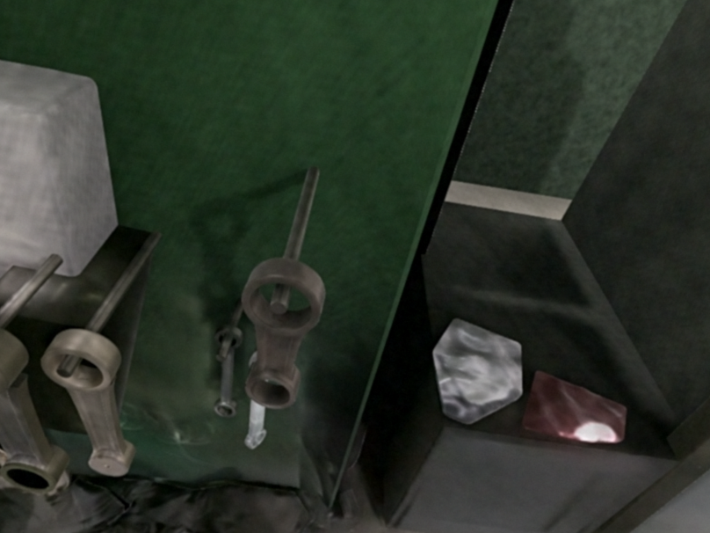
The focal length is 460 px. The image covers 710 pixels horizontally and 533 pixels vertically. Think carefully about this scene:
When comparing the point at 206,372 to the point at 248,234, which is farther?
the point at 206,372

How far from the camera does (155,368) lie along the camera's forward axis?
42.5 cm

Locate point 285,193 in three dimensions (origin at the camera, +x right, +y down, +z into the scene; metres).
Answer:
(-0.050, -0.050, 0.324)

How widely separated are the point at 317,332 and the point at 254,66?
8.81 inches

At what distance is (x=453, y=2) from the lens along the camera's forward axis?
0.247 meters

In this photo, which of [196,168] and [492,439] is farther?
[492,439]

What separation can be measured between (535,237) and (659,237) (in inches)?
7.67

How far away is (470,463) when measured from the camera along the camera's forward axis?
0.485 metres

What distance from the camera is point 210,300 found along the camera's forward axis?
37.9cm

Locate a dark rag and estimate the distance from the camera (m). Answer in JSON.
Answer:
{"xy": [163, 521], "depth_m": 0.512}

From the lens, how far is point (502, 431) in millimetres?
455

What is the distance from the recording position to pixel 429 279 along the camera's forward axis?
630mm

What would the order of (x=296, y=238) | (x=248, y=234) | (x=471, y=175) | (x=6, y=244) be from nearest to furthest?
(x=296, y=238) < (x=6, y=244) < (x=248, y=234) < (x=471, y=175)

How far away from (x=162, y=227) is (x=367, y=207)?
0.488 feet

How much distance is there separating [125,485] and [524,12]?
130.1 centimetres

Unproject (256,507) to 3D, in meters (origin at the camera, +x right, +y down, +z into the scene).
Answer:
(-0.125, 0.302, 0.550)

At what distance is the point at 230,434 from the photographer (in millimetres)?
513

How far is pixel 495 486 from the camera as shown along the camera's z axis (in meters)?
0.513
